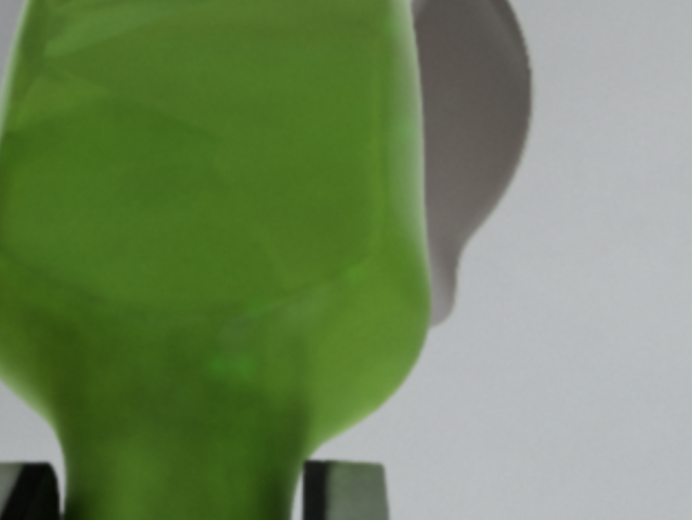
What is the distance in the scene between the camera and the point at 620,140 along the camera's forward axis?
1.036 ft

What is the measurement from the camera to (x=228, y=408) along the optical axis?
9.6 cm

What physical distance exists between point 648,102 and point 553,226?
0.136ft

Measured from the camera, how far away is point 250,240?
0.10 m

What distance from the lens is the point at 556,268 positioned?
33.9cm

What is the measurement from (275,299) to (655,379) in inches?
11.28

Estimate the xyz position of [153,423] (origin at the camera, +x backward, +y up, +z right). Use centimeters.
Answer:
(-9.4, -1.3, -1.5)

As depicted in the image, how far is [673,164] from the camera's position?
32.1 centimetres

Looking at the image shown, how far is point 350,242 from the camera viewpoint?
3.98 inches

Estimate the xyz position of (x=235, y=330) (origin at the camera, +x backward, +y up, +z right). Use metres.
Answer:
(-0.096, -0.006, -0.009)

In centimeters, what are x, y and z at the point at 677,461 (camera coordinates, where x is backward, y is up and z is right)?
(-38.6, -6.4, 10.5)

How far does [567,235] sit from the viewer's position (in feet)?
1.09

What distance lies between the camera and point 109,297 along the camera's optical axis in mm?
97

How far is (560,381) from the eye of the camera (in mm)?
364
